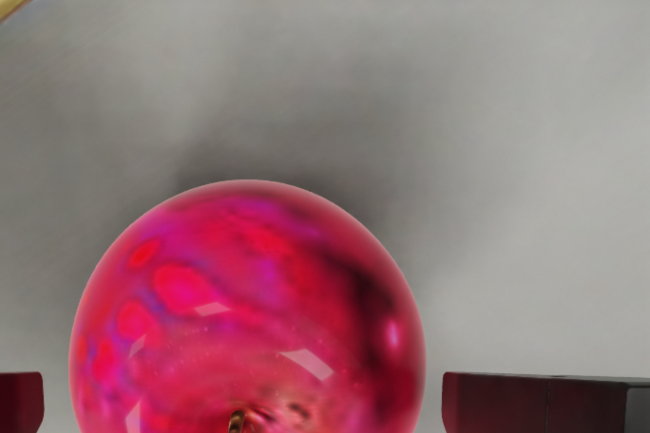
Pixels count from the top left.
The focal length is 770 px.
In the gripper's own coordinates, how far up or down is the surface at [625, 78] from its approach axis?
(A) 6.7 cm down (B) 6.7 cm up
B
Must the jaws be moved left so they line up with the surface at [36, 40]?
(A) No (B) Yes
B
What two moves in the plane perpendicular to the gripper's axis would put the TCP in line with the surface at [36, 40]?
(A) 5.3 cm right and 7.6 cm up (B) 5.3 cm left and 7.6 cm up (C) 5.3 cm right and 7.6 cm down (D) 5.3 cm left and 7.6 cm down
B
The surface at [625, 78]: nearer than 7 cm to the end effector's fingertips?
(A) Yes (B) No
B
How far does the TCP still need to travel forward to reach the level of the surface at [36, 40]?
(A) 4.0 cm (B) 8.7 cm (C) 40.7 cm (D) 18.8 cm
A
